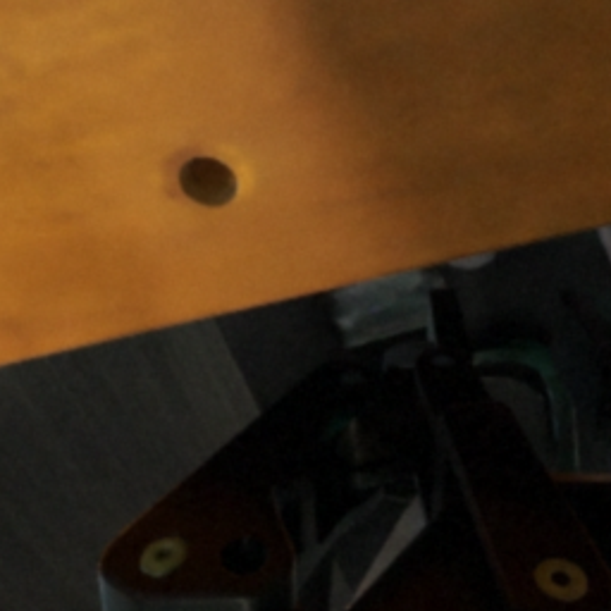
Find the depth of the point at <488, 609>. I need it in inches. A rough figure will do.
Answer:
3 in.
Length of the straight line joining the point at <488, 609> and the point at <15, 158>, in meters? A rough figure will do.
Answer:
0.08 m.
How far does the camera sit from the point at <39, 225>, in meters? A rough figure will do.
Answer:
0.09 m.
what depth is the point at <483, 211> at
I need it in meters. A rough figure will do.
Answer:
0.08 m.
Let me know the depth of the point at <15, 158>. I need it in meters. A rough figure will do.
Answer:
0.09 m.
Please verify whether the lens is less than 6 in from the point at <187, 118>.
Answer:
Yep.
